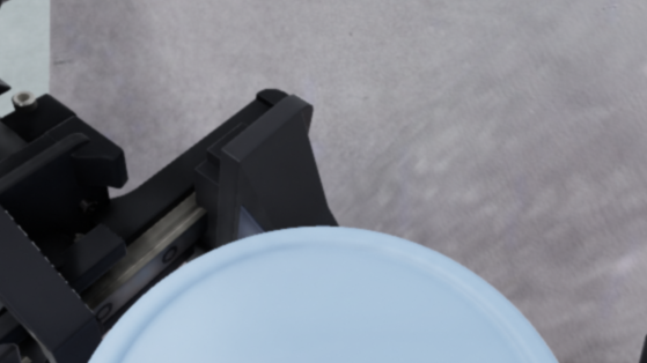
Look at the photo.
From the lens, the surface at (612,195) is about 0.442 m away.
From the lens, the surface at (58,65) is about 0.483 m away.
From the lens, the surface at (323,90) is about 0.482 m away.
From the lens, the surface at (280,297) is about 0.074 m away.
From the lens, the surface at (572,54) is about 0.517 m away.
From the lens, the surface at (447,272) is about 0.076 m away.
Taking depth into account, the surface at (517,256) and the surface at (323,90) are 0.198 m apart.
